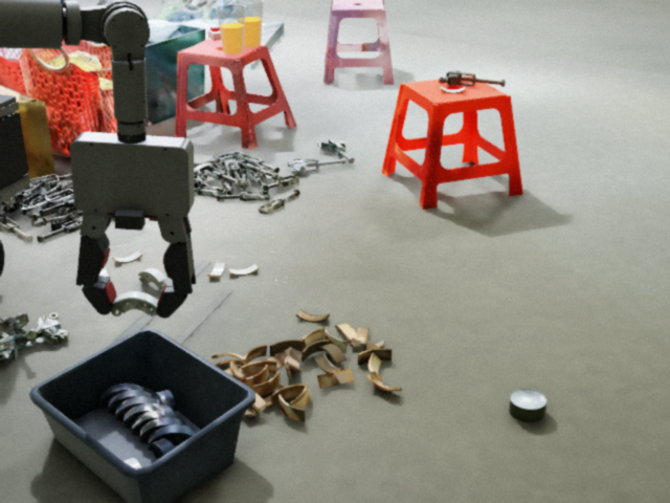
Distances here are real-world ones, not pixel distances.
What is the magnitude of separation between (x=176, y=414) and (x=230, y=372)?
0.417 ft

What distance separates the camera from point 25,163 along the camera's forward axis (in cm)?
192.7

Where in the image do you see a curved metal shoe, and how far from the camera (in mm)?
[126,304], 1569 mm

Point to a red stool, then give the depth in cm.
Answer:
(276, 104), 290.2 cm

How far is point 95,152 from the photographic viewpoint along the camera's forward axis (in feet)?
4.713

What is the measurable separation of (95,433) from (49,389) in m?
0.104

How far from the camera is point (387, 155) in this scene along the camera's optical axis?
258.6 cm

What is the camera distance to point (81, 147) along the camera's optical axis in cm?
143.4

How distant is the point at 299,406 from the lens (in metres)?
1.614

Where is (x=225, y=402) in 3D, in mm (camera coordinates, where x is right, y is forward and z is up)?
(-173, 1539, -239)

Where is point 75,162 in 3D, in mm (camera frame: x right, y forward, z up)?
(-385, 1445, 132)

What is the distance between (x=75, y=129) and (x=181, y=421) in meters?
1.327

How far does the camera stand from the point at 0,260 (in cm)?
201.5

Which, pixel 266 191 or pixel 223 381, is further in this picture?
pixel 266 191

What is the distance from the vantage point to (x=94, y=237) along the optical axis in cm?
150.0

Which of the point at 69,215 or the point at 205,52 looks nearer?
the point at 69,215

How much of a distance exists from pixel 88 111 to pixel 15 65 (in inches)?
14.00

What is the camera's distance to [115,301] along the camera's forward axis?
156.2 cm

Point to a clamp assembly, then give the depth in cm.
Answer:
(453,75), 244.9 cm

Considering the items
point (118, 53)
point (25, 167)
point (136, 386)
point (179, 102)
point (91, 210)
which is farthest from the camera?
point (179, 102)
